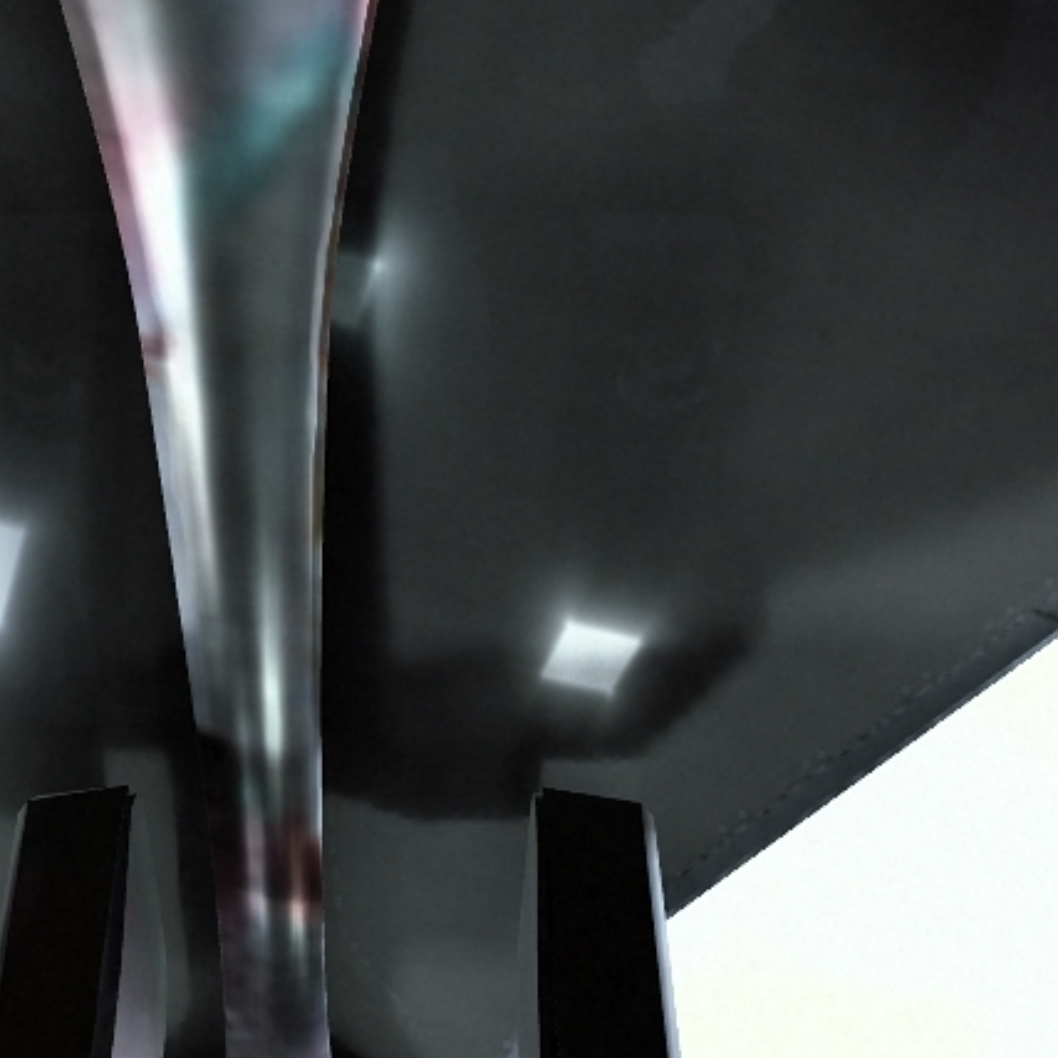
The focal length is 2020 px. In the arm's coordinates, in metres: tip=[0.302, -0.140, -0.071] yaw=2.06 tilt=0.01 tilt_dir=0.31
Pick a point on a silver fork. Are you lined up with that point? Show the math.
Silver fork: at (278, 21)
Where the gripper would land: (340, 744)
Gap right in the picture ≈ -0.002 m
Gap up in the picture ≈ 0.054 m
Picture right, in the arm's axes = (cos(yaw), sin(yaw)) = (cos(2.06), sin(2.06)) = (-0.470, 0.883)
Picture up, in the arm's axes = (-sin(yaw), cos(yaw)) = (-0.883, -0.470)
Move = gap right · picture right + gap up · picture up = -0.002 · (-0.470, 0.883) + 0.054 · (-0.883, -0.470) = (-0.047, -0.027) m
New position = tip + move = (0.302, -0.140) + (-0.047, -0.027) = (0.255, -0.167) m
Distance to move = √((-0.047)² + (-0.027)²) = 0.054 m
Lined up (within 0.02 m)? 0.054 ≥ 0.02, so no
